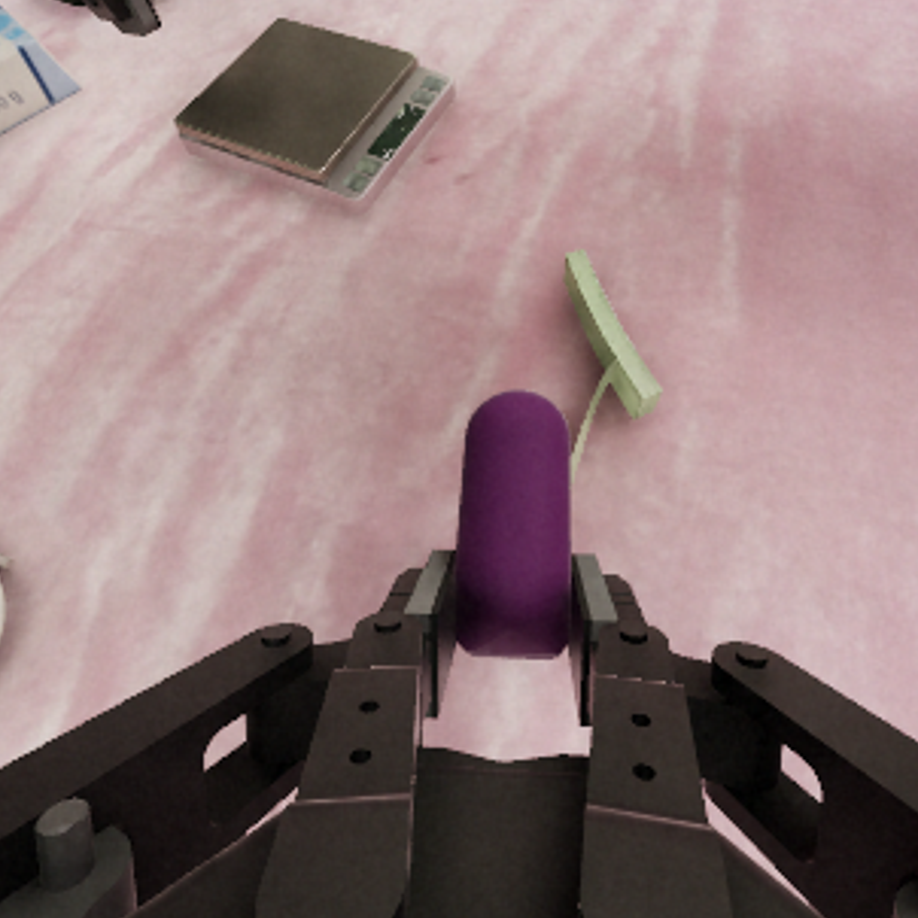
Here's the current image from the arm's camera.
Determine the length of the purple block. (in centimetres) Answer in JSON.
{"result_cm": 6.3}
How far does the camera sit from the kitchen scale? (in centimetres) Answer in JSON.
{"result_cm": 30.1}
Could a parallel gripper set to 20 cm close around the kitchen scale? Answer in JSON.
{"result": true}
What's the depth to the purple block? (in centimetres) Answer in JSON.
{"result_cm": 12.3}
